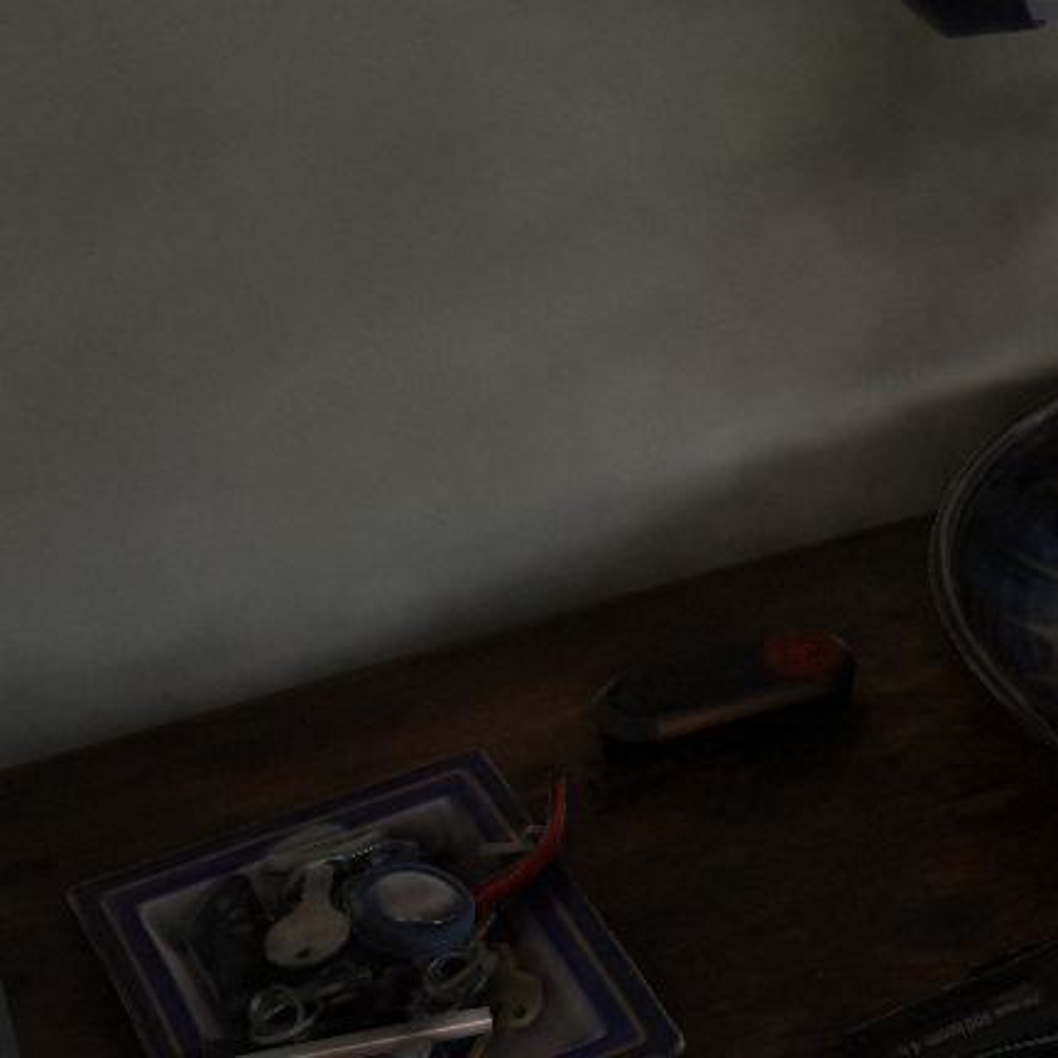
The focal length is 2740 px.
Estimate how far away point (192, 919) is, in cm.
86.7
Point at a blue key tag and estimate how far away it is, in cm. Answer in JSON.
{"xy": [397, 917], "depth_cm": 83.2}
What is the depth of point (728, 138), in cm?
97.0
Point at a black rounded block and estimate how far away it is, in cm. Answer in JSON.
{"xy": [672, 704], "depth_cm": 95.6}
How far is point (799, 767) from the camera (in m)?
0.965
